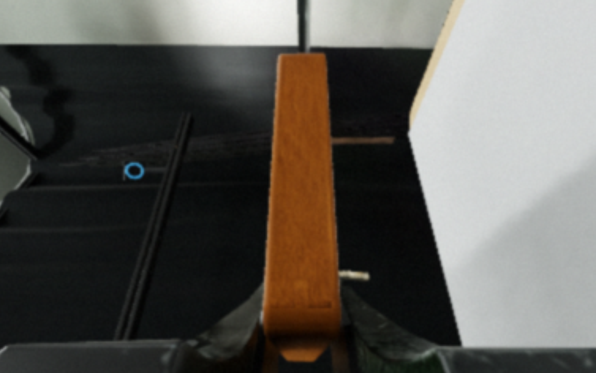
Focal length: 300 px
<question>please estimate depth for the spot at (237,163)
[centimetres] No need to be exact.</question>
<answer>About 154 cm</answer>
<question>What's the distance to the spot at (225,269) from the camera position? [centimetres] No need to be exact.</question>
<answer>About 115 cm</answer>
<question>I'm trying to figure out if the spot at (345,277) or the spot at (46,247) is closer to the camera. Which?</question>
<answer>The spot at (345,277)</answer>
